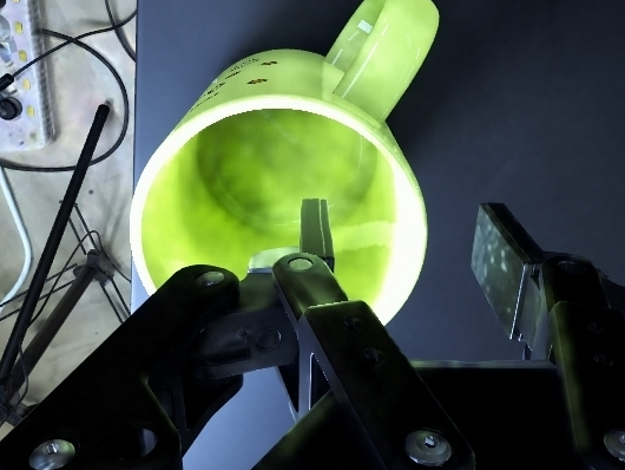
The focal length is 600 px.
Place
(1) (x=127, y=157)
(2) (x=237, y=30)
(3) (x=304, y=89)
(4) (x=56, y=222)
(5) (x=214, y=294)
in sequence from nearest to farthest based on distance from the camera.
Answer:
(5) (x=214, y=294)
(3) (x=304, y=89)
(2) (x=237, y=30)
(4) (x=56, y=222)
(1) (x=127, y=157)

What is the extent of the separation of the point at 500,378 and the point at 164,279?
0.116 meters

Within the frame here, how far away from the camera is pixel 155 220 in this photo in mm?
182

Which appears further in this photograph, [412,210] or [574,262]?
[412,210]

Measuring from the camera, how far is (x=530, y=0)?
9.25 inches

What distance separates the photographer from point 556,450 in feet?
0.273

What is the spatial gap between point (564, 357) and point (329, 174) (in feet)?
0.575

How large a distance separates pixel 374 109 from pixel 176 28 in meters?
0.110

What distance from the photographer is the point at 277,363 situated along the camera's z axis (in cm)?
12.7

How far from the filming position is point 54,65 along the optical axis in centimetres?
96.1

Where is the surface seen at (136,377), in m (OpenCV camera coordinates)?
(-0.027, 0.022, 0.092)

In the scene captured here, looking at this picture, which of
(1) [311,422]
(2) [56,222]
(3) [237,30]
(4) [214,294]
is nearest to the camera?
(1) [311,422]

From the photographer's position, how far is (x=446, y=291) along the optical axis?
0.291 m

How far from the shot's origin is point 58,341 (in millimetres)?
1186

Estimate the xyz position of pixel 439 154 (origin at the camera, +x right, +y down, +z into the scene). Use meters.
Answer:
(0.056, -0.036, 0.262)

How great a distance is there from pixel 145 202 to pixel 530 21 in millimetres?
170

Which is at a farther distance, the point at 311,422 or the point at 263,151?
the point at 263,151

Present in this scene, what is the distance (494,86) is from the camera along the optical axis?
0.249 meters

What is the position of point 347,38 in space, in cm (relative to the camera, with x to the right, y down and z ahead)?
(1.3, -7.3, 22.2)

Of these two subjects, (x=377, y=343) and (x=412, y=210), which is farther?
(x=412, y=210)

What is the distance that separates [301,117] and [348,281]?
76 millimetres

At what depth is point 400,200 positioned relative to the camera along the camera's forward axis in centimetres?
19.0

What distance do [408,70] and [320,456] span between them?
118 mm
